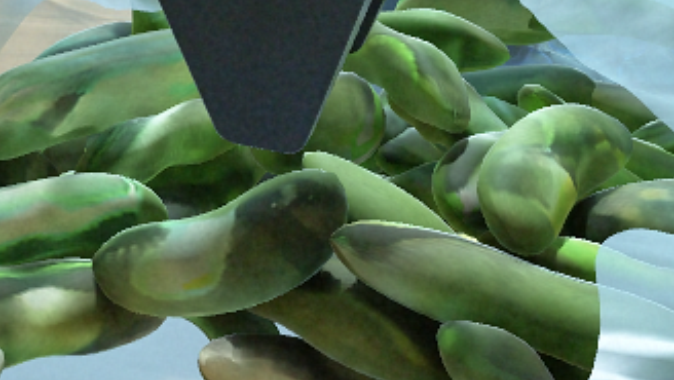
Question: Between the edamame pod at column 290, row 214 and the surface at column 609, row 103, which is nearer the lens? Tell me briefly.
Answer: The edamame pod at column 290, row 214 sits closer.

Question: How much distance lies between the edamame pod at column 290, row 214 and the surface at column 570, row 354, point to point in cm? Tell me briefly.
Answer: Straight line: 4.1cm.

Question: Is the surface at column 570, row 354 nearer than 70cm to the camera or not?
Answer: Yes

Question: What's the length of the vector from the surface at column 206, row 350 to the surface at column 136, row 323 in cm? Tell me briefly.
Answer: Estimated: 1.0cm.

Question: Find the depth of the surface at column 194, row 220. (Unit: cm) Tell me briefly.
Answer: 28.1cm.

